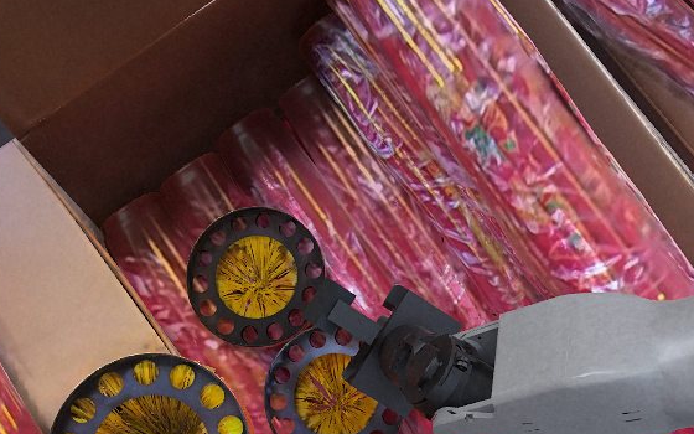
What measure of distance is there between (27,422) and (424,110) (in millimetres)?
476

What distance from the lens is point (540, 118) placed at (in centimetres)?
93.6

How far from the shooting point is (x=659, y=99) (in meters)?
1.021

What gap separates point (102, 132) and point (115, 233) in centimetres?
13.8

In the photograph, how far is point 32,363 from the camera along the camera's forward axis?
95.0 cm

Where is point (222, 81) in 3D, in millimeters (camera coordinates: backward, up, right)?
(-1211, 167, -153)

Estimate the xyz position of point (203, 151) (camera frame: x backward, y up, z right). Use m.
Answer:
(-1.372, 0.091, -0.199)

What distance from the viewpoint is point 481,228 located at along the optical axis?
1.089 m

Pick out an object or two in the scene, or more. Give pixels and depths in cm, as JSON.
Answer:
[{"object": "black holed ring", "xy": [293, 370], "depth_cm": 114.8}]

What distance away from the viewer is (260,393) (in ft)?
3.774

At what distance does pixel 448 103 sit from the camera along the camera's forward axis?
3.136 ft

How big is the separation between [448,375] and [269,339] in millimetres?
433

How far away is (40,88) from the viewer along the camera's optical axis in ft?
3.248

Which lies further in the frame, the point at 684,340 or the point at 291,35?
the point at 291,35

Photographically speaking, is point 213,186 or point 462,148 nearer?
point 462,148

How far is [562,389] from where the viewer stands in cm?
69.9

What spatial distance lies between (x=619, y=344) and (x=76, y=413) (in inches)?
17.25

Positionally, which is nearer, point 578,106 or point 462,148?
point 462,148
